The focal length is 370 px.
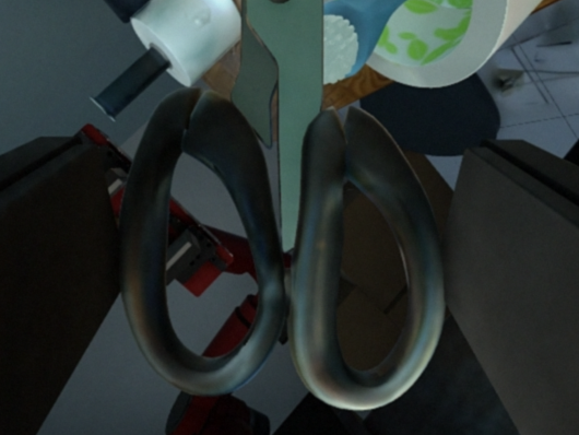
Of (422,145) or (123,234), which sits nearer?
(123,234)

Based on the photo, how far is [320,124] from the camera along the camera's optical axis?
0.067 m

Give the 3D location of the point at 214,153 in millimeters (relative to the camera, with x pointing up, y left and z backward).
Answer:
(12, 14, -66)

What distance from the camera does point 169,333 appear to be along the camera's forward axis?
0.069 m

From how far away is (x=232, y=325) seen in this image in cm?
62.4

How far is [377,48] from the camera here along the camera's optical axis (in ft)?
0.666

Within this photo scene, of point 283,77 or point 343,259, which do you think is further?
point 343,259

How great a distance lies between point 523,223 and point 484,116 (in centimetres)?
153.2

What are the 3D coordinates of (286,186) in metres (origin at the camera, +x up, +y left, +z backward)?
(0.006, 0.001, -0.070)

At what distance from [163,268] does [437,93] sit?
1557mm

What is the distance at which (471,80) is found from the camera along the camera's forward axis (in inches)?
51.69

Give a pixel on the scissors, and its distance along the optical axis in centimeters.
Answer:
(192, 113), 6.6 centimeters

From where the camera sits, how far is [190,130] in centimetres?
6.6

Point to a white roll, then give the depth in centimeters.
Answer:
(214, 22), 45.6 centimeters

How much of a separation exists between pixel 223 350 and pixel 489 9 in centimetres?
59.6

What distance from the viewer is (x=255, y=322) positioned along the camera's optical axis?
0.220 ft

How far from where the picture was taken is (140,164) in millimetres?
66

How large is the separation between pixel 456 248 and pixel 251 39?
54 mm

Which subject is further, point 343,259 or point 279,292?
point 343,259
